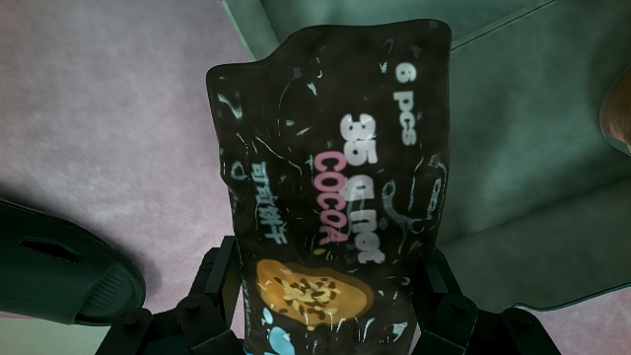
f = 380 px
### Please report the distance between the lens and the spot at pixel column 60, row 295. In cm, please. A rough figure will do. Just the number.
33

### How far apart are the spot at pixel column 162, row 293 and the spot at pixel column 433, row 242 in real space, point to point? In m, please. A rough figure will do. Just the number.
0.33

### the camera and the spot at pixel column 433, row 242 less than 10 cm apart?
No.

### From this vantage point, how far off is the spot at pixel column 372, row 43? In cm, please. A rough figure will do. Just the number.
12

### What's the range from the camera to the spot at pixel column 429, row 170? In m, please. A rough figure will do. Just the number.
0.13

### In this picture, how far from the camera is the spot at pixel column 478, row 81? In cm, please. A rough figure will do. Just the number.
28

